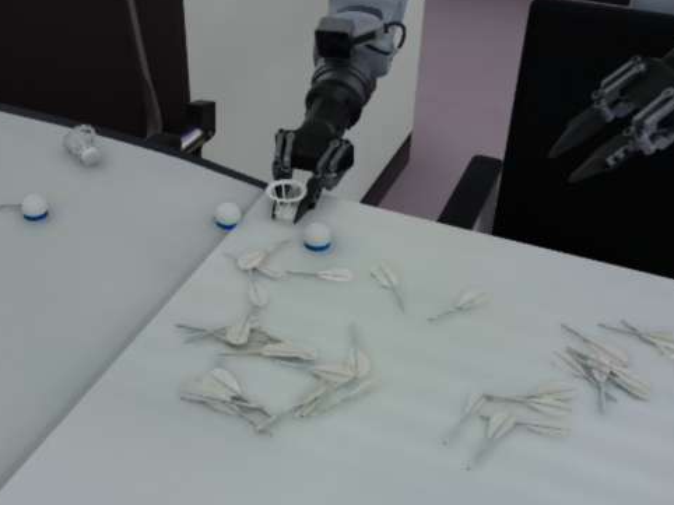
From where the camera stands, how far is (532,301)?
0.841 metres

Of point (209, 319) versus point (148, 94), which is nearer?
point (209, 319)

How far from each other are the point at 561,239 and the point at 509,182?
0.381 ft

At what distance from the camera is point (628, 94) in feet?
2.783

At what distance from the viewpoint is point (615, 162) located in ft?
2.700

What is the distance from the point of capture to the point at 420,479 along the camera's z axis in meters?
0.664

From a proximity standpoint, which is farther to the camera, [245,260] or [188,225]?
[188,225]

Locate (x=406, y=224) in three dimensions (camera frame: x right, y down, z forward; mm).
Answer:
(73, -30, 938)

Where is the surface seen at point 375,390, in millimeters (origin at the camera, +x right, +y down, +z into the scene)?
(32, 116, 737)

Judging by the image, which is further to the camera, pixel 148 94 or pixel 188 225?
pixel 148 94

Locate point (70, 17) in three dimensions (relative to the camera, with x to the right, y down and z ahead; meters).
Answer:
(-0.403, -0.356, 1.304)

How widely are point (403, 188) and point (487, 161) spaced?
1.160 m

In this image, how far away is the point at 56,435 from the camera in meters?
0.680

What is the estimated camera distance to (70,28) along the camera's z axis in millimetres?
1316

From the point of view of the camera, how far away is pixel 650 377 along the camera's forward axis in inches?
30.10

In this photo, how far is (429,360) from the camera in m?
0.770

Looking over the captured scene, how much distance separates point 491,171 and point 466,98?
1.679 meters

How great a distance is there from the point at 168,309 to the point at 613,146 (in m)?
0.433

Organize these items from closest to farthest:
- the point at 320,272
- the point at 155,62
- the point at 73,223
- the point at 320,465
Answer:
the point at 320,465
the point at 320,272
the point at 73,223
the point at 155,62

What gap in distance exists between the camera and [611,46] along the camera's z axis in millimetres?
1138

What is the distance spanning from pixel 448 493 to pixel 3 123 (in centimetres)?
76.2

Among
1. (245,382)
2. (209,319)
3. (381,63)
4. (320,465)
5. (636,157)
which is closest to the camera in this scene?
(320,465)

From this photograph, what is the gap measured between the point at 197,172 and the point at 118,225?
0.440 feet
